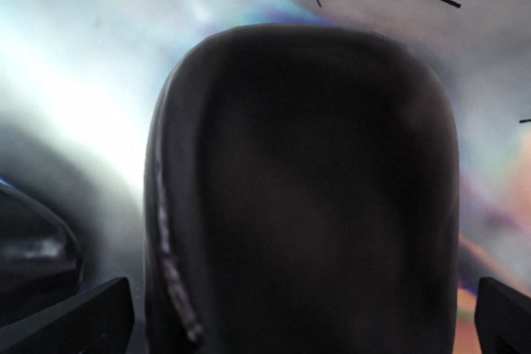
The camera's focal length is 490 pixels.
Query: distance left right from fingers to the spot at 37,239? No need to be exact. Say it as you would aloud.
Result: Left: seven centimetres
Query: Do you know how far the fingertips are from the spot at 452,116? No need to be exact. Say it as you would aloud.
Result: Six centimetres
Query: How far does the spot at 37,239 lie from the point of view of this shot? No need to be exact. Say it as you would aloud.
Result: Fourteen centimetres
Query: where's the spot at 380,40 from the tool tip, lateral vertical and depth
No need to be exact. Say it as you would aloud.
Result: Right: two centimetres, up: six centimetres and forward: one centimetre
